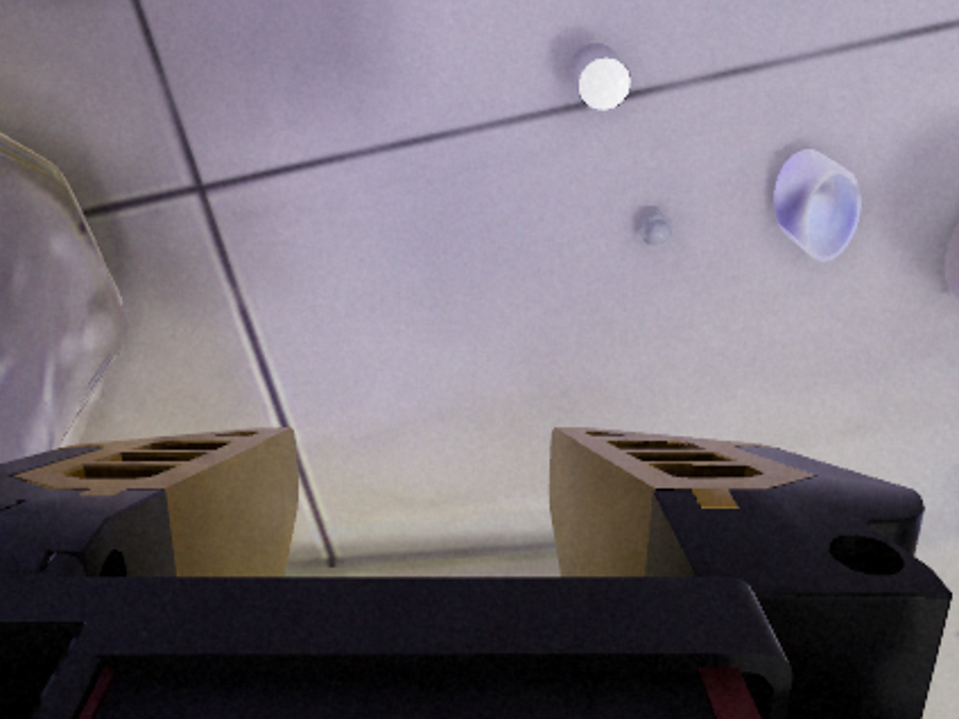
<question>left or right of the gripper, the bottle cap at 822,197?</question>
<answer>right</answer>
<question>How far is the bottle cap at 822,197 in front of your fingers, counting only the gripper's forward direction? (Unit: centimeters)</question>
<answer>16.4</answer>
